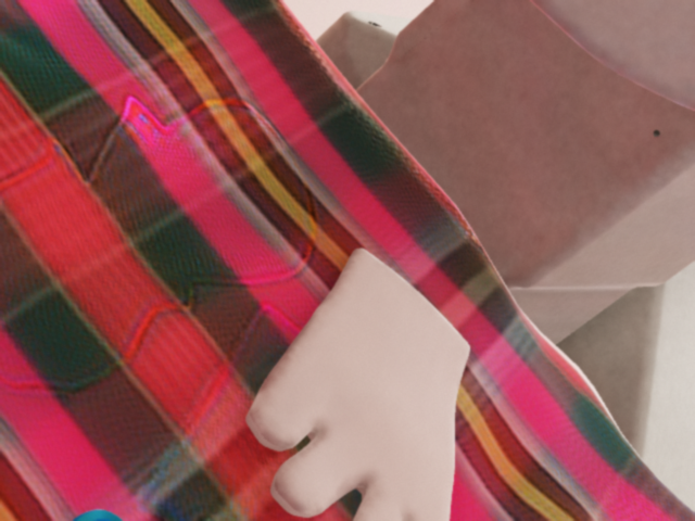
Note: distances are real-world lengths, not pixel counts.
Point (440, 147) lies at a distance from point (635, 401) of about 251 millimetres.
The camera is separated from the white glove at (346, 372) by 906 millimetres.
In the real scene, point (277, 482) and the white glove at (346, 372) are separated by 81 millimetres, point to point.
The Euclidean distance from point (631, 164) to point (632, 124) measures 22 millimetres.
